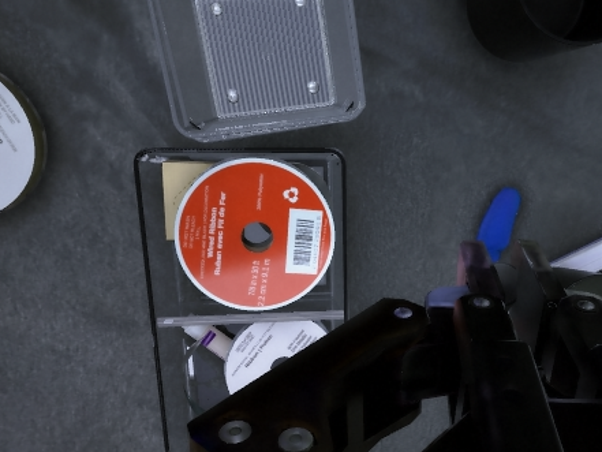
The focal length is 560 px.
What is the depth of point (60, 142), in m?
0.37
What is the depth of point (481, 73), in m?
0.40
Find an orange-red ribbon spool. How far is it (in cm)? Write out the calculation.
Pixel: (213, 212)
Edge pixels: (175, 232), (334, 232)
Span in pixels = 334 - 175 = 159 px
Real span ≈ 9.8 cm
Distance from the camera = focal length · real span / span in pixels = 560 · 9.8 / 159 = 34.5 cm
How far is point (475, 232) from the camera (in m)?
0.43
